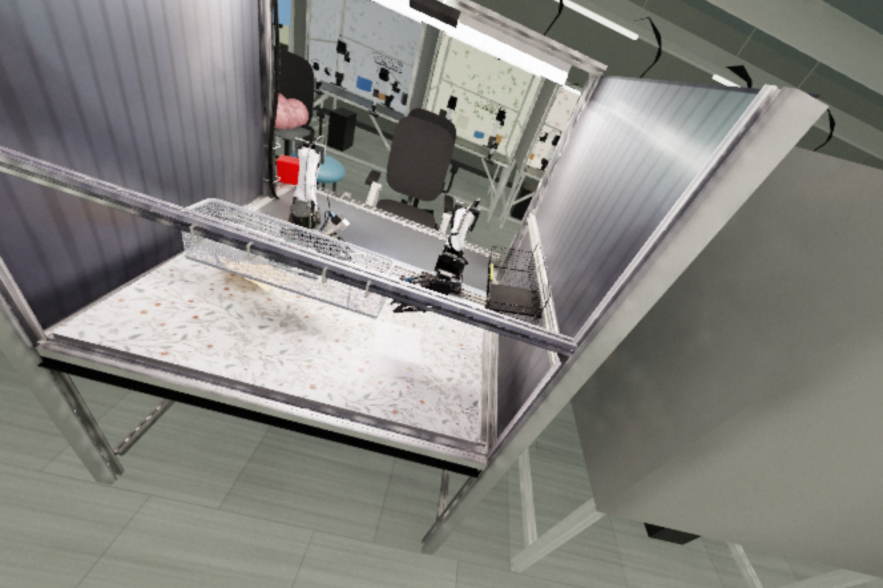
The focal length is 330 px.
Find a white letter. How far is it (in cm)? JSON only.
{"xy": [406, 345], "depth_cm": 116.6}
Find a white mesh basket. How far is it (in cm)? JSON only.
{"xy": [313, 295], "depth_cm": 68.3}
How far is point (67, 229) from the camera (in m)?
0.810
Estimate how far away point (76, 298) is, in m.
0.897
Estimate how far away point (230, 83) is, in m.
1.153
